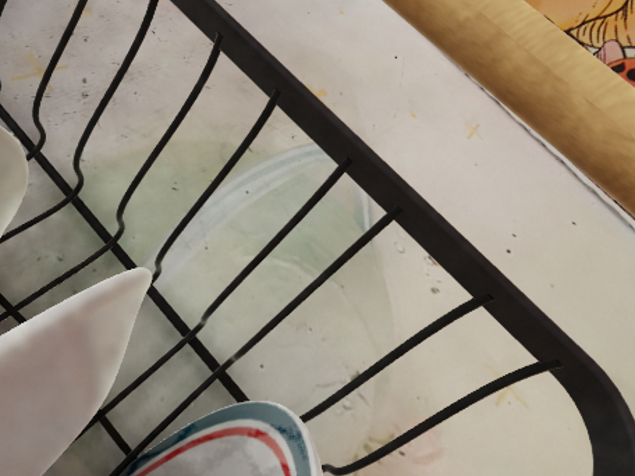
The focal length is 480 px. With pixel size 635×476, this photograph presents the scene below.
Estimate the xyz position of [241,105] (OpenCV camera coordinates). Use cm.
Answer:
(-5.2, -8.9, 31.2)

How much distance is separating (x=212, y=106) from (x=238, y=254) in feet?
0.343

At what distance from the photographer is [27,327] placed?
59 millimetres

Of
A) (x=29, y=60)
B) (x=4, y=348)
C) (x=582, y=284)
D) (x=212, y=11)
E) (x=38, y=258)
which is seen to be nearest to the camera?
(x=4, y=348)

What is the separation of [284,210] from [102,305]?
8.46 inches

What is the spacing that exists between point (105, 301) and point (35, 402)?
0.058ft

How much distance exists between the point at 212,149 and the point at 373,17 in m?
0.225

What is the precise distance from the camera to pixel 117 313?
0.087 m

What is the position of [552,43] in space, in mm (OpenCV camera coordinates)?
(42, -36, 95)

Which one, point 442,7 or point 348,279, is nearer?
point 442,7

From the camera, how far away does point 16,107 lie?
0.242 meters

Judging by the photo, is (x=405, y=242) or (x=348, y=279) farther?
(x=405, y=242)

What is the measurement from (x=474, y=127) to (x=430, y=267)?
0.148 meters

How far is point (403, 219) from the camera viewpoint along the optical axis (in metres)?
0.133

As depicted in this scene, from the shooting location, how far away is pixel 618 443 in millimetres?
123

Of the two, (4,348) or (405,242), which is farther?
(405,242)

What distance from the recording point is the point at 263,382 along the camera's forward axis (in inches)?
9.39

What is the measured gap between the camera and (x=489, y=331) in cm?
31.2

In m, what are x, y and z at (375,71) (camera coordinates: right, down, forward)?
(0.043, -0.133, 0.387)

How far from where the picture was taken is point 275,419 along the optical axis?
0.120 meters

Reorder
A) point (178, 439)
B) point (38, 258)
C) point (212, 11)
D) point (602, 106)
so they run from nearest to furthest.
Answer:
1. point (602, 106)
2. point (212, 11)
3. point (178, 439)
4. point (38, 258)

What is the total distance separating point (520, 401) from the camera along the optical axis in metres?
0.298

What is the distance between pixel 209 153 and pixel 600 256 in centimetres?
29.1
